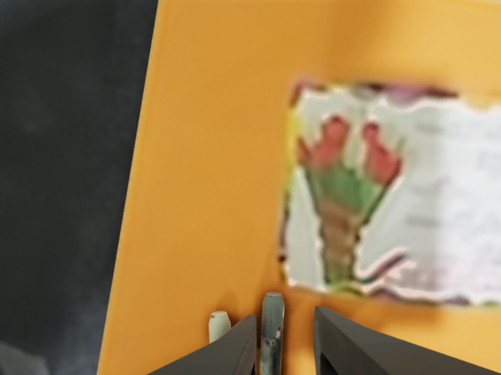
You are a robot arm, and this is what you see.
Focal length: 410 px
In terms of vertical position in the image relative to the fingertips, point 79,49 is further up.
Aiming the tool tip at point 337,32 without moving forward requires 0.6 inches to the right and 3.4 inches up.
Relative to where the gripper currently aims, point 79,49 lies 3.5 inches to the left and 3.4 inches up.
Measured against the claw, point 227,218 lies left.
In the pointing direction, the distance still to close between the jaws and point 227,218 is 0.4 inches.
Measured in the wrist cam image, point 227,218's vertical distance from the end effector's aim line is 1.3 inches up.
